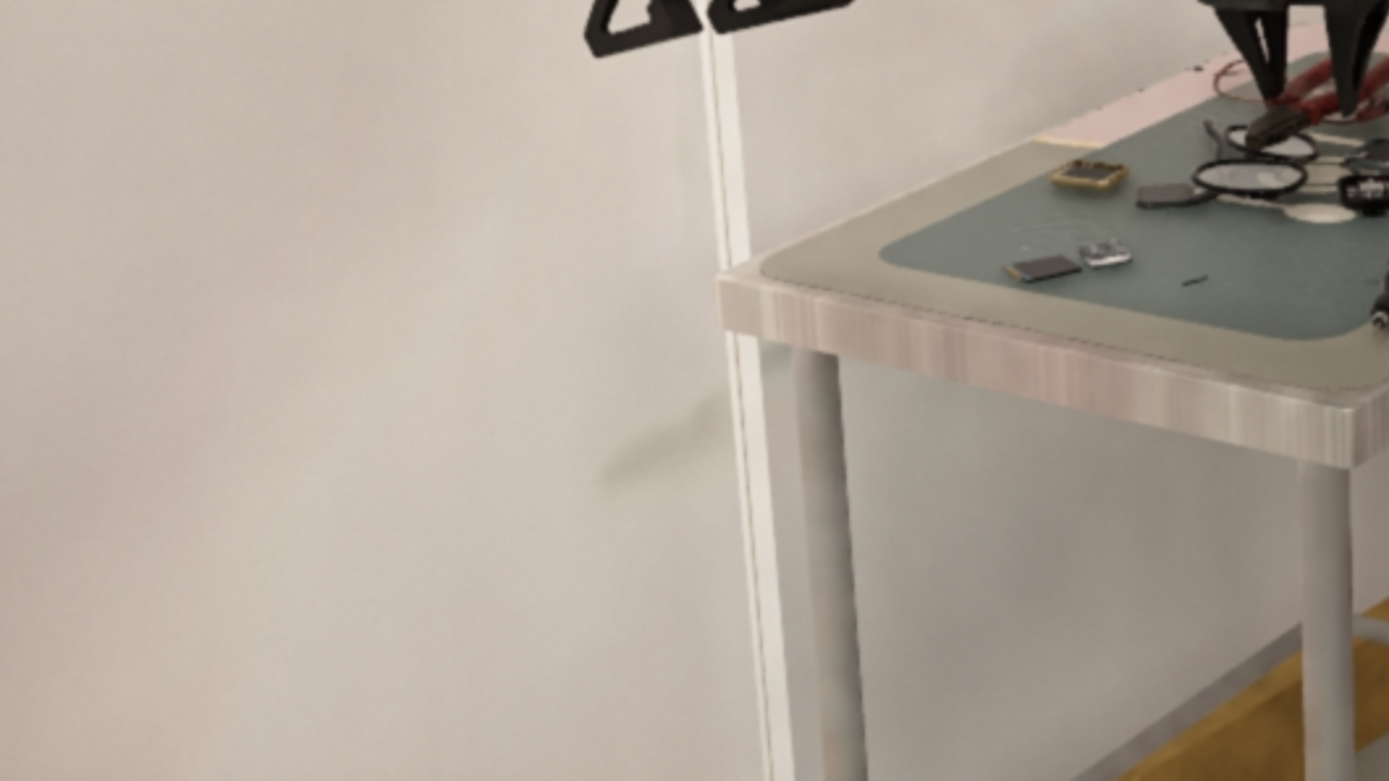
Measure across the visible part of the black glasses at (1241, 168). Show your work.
Physical size ≈ 6.3 cm
Opposite edges: (1205, 163), (1307, 177)
Size in pixels = sqrt((1307 - 1205)^2 + (177 - 163)^2) = 103 px
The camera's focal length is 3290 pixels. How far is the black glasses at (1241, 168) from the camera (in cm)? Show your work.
Depth = focal length * physical size / size in pixels = 3290 * 6.3 / 103 = 201.2 cm
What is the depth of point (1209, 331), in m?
1.741
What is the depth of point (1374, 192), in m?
1.922
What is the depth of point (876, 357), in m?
1.823
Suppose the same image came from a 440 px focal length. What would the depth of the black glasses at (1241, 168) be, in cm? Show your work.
Depth = focal length * physical size / size in pixels = 440 * 6.3 / 103 = 26.9 cm
